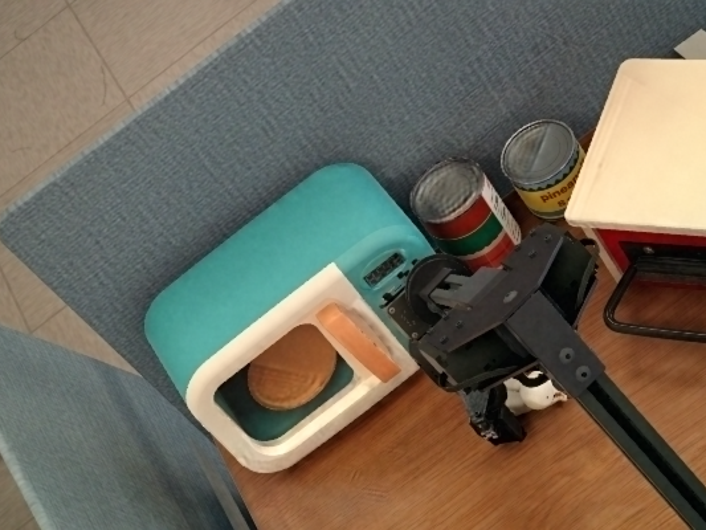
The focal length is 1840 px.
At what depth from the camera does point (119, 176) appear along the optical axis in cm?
137.4

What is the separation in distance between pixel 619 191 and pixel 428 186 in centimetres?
18.3

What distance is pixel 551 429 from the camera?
4.518ft

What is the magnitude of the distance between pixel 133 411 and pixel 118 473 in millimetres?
135

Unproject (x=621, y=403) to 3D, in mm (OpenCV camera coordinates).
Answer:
(145, 75, 994)

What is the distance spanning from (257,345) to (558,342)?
0.425 metres

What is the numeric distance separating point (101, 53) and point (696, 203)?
6.077 ft

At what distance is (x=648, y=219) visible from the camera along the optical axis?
1314mm

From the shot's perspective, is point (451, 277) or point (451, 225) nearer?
point (451, 277)

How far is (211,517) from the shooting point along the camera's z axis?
1556mm

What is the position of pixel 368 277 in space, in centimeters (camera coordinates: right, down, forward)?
(1.2, 0.9, 137.1)

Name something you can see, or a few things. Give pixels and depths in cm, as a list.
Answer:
- teal toy microwave [325, 255]: 137.1 cm

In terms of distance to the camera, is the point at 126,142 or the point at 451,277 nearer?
the point at 451,277

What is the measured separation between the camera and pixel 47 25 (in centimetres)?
312.2

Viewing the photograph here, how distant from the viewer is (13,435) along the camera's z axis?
1436 mm

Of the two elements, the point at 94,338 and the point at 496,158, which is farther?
the point at 94,338

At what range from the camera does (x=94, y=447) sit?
4.968 feet

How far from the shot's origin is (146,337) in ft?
4.860
